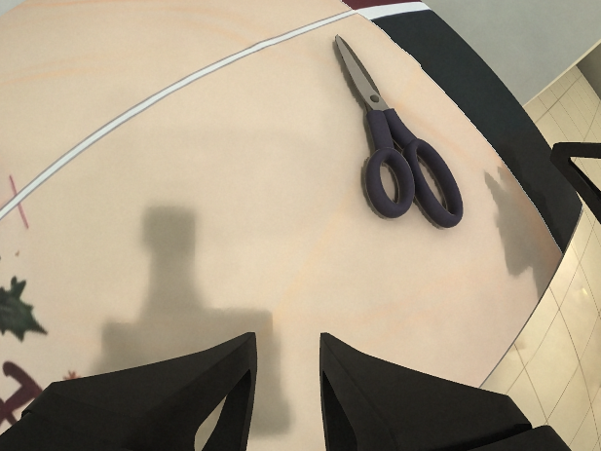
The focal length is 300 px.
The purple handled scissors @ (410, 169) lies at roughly 21 cm from the camera.
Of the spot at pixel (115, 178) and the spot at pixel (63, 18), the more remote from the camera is the spot at pixel (63, 18).
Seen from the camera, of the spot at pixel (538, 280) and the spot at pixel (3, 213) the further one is the spot at pixel (538, 280).
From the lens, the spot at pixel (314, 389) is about 17 cm away.
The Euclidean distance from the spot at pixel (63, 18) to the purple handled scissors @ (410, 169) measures 39 cm.
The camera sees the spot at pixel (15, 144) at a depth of 16 cm.
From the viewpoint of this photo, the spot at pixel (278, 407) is 16 cm away.
